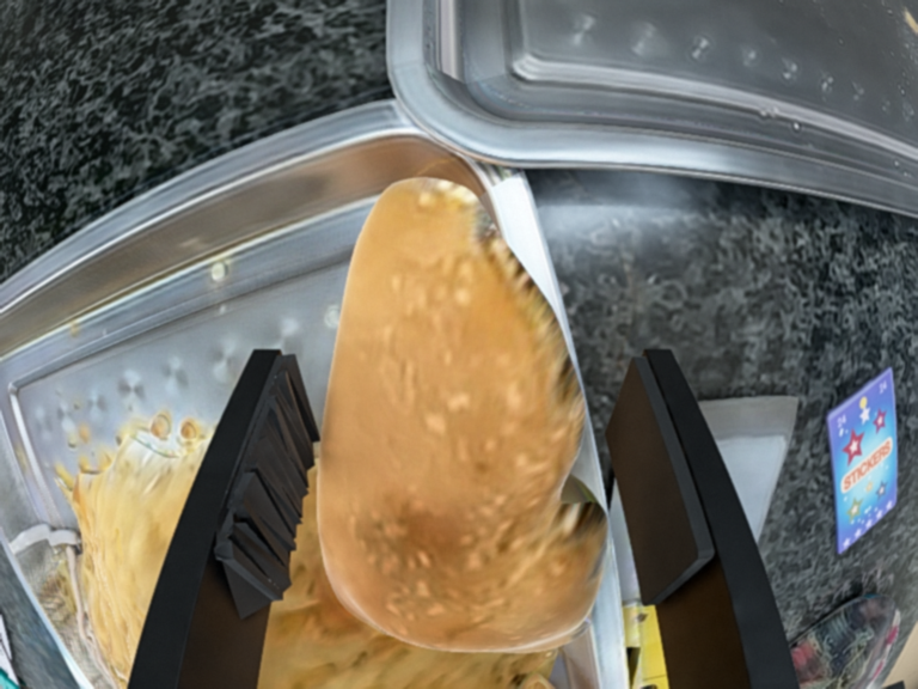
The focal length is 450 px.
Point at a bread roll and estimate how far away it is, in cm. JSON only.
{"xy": [403, 438], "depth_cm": 9.2}
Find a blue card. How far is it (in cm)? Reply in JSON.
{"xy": [861, 452], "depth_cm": 15.0}
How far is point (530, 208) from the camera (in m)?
0.122
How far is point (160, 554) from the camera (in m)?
0.127
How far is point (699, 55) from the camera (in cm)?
13.3
